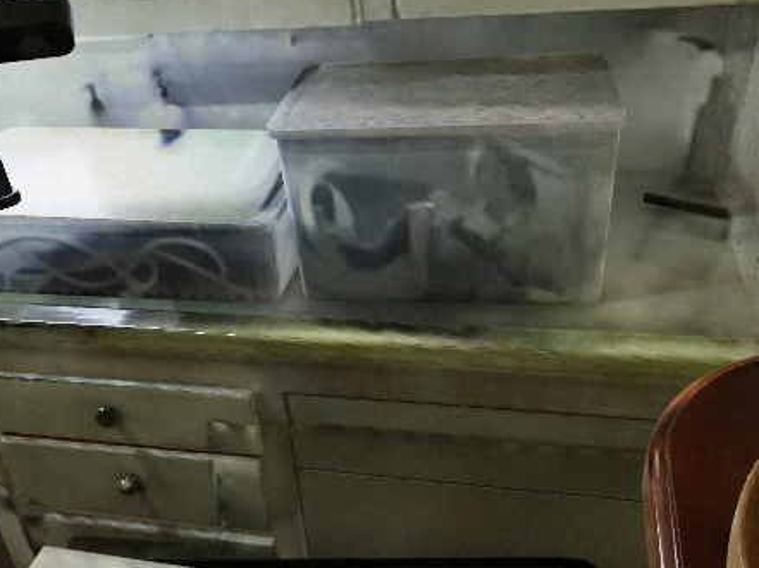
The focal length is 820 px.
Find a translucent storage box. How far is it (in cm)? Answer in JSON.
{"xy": [508, 203], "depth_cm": 100.4}
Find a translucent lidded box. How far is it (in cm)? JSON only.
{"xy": [573, 80], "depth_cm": 106.0}
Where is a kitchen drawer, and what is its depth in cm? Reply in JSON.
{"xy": [45, 408], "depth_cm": 123.3}
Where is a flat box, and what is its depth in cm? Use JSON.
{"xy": [98, 264], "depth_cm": 116.9}
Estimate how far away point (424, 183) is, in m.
1.008
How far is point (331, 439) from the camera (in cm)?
116.4
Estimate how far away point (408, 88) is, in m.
1.093
